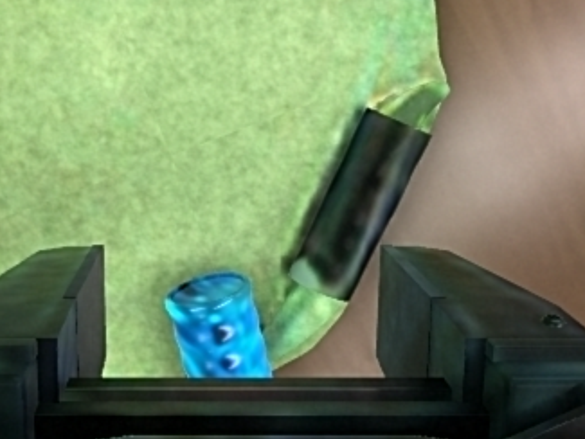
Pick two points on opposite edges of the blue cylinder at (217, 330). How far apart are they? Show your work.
Actual span ≈ 2.1 cm
Opposite edges: (176, 340), (258, 321)
Apparent span = sqrt((258 - 176)^2 + (340 - 321)^2) = 84 px
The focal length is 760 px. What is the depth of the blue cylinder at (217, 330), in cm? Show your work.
Distance = focal length * actual span / apparent span = 760 * 2.1 / 84 = 19.0 cm
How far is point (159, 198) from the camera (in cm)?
20.0
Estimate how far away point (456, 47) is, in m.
0.196
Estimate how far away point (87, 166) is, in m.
0.198
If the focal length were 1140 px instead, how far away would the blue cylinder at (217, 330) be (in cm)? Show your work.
Distance = focal length * actual span / apparent span = 1140 * 2.1 / 84 = 28.5 cm
